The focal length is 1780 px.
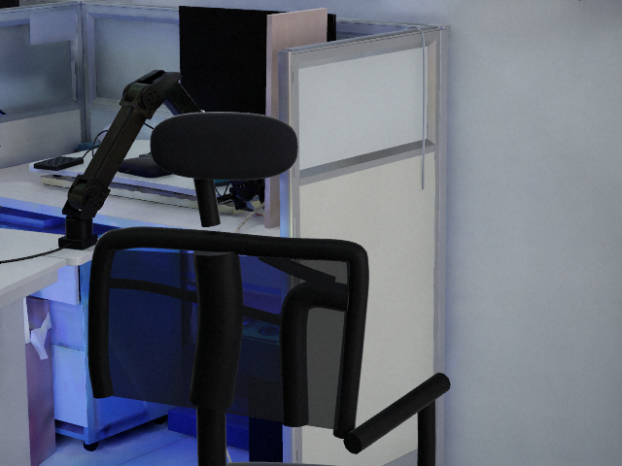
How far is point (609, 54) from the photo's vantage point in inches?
165.16

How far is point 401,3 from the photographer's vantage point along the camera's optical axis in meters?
4.53

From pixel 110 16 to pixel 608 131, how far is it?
1.60 m

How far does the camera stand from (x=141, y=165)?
4558 mm

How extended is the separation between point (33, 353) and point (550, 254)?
1.40 meters

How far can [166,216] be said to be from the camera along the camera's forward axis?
4384mm

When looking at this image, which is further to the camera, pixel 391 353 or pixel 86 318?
pixel 86 318

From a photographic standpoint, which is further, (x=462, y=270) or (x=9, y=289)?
(x=462, y=270)

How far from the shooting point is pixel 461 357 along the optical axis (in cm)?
461.4

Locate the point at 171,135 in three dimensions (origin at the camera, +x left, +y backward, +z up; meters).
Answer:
(0.237, -3.018, 0.166)

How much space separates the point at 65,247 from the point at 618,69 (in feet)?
4.45

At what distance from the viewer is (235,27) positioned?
4.70 meters

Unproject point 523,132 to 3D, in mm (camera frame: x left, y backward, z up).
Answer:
(-522, -4378, 247)

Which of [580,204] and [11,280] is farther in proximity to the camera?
[580,204]

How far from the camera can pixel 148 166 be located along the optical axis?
454.4 cm

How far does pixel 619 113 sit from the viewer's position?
165.64 inches

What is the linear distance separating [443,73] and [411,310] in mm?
601
